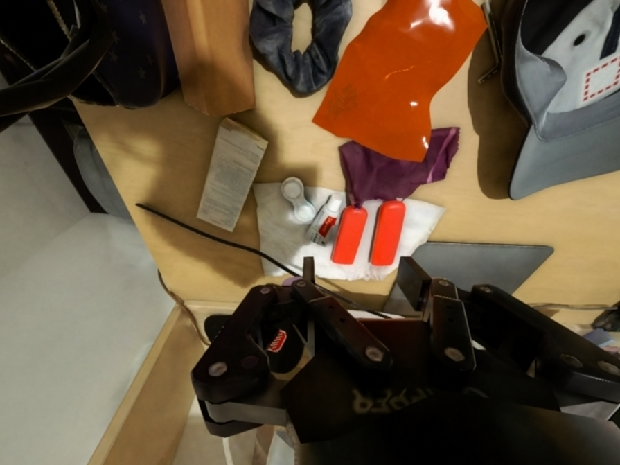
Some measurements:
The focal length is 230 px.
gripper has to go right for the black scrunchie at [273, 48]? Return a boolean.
False

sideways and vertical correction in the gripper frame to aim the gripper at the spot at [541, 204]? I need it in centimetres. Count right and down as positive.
+30.9, -1.2

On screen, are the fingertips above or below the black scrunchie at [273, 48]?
Below

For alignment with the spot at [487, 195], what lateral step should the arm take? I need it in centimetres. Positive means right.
+22.2

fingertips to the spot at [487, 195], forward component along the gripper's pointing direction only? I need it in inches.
7.3

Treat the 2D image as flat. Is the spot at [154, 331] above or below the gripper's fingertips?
Below

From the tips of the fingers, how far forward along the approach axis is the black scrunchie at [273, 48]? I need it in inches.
4.7

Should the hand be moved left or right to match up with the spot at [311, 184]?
left

